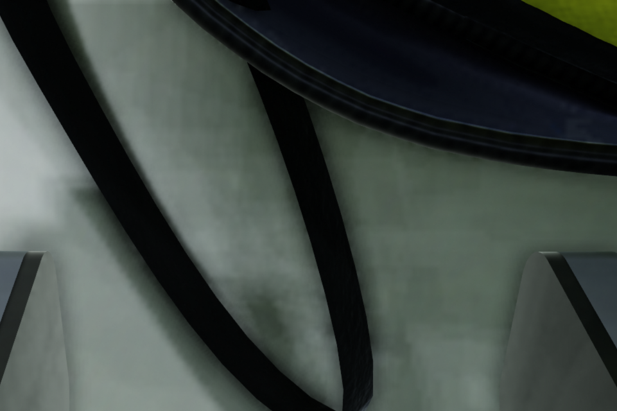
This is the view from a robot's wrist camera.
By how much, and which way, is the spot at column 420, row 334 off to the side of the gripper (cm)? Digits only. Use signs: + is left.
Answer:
-1.7
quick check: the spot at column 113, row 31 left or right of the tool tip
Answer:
left
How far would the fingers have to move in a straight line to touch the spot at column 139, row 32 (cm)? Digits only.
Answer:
4.1
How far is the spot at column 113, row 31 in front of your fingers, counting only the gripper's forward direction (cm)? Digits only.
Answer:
3.2
